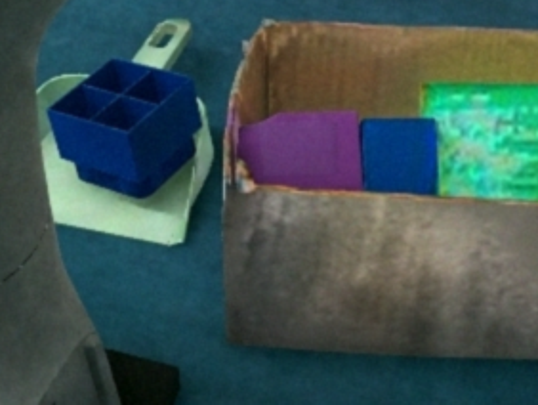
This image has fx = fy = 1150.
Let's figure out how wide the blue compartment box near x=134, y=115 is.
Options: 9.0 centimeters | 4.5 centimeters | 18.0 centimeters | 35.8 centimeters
9.0 centimeters
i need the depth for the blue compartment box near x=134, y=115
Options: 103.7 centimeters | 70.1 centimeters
70.1 centimeters
